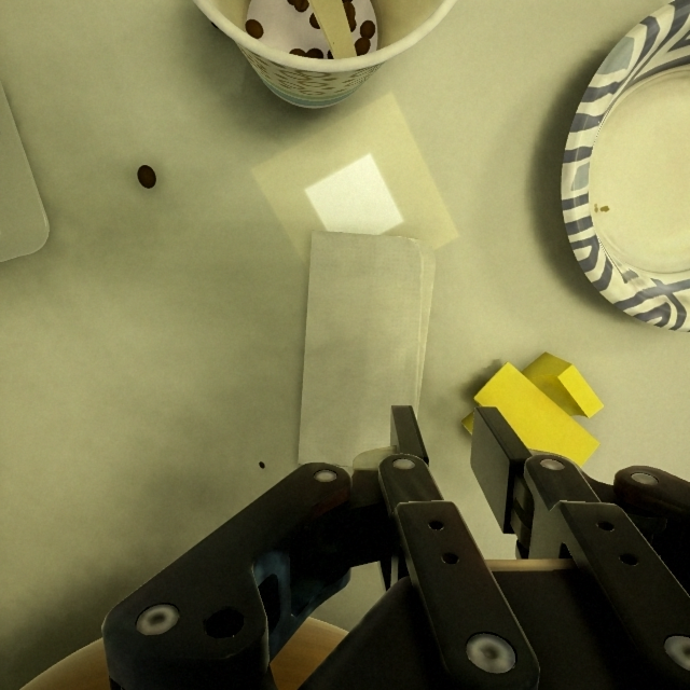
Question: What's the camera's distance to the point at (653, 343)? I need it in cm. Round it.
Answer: Roughly 29cm.

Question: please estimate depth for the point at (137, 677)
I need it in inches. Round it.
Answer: Roughly 3in.

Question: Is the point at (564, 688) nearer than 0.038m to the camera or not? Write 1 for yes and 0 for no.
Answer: 0

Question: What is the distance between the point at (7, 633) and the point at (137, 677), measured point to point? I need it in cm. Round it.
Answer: Roughly 30cm.

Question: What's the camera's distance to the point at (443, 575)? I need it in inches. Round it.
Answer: Roughly 3in.

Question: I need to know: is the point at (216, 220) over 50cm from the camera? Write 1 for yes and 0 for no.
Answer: 0

